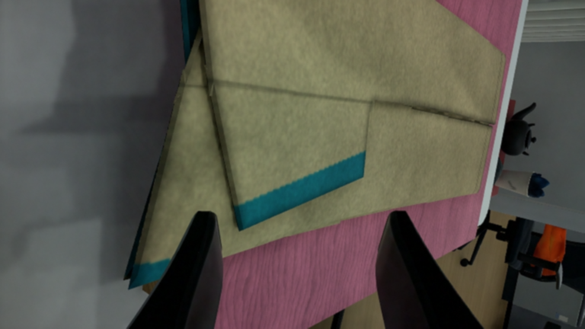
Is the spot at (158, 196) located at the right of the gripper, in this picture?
no
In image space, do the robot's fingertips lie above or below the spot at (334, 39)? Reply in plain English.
The robot's fingertips appear below the spot at (334, 39) in the photo.
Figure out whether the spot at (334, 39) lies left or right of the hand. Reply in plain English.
The answer is right.
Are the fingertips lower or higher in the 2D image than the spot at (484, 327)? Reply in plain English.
In the 2D image, the fingertips appear higher than the spot at (484, 327).
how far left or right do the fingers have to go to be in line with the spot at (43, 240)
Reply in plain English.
About 12.7 cm to the left, I think.
